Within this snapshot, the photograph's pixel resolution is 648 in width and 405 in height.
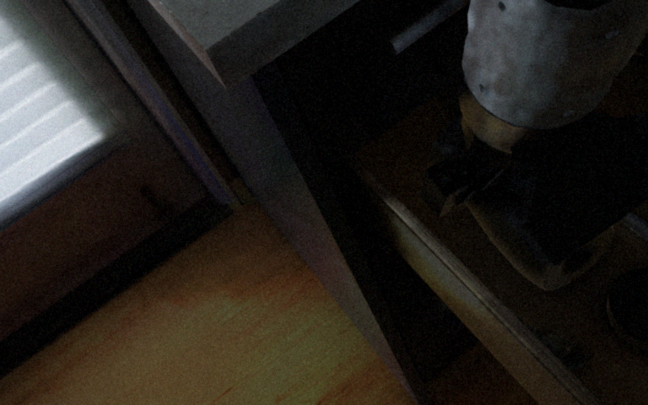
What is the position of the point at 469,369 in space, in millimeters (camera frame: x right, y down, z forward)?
(262, 301, 1152)

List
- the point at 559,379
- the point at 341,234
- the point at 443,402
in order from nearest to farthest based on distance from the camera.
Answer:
the point at 559,379
the point at 341,234
the point at 443,402

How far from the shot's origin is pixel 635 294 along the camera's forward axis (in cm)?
54.1

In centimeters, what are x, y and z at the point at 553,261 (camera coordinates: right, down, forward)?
(14.5, 3.7, 40.4)

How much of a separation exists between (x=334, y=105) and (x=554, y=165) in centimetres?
17.8

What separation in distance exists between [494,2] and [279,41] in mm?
162

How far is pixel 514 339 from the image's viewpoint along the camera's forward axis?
0.474 meters

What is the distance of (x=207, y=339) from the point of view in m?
1.325

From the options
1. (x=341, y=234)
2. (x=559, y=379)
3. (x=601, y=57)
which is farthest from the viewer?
(x=341, y=234)

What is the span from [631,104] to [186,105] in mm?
831

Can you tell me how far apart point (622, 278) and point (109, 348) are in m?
1.130

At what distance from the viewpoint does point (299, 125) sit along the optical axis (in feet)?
1.631

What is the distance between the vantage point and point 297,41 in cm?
42.3

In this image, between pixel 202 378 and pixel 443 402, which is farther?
pixel 202 378

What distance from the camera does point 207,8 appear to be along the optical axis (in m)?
0.409

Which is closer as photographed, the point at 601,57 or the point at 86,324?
the point at 601,57

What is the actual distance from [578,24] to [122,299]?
1323 millimetres

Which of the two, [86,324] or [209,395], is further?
[86,324]

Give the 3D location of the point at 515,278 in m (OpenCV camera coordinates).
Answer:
(0.174, 0.069, 0.581)

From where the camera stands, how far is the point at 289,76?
0.463 metres

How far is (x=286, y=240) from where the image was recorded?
1406 mm

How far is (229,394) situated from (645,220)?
2.932ft

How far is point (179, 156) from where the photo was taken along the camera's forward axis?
1377 mm
